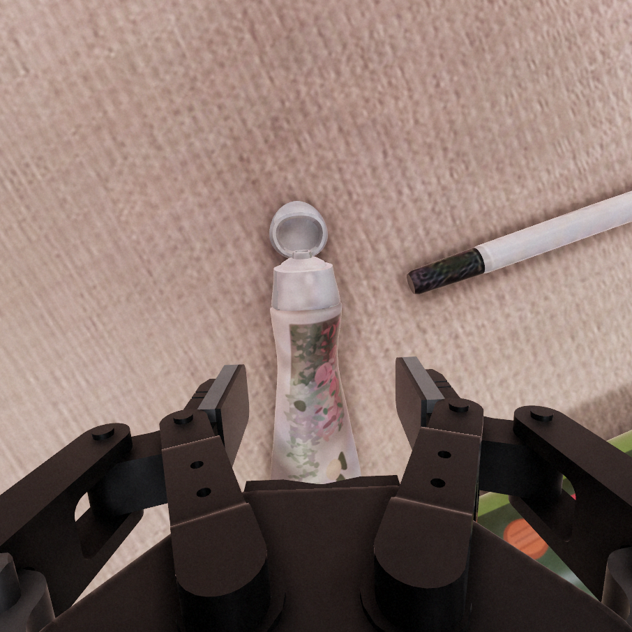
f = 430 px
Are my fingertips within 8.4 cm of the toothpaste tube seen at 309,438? Yes
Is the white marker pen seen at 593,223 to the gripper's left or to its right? right
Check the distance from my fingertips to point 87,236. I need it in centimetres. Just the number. 15.5
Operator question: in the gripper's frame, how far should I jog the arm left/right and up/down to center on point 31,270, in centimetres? left: 15.1, up: 3.0
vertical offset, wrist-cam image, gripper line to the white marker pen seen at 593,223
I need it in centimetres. up: 5.5
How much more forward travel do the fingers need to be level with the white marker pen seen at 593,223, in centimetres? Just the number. 8.1
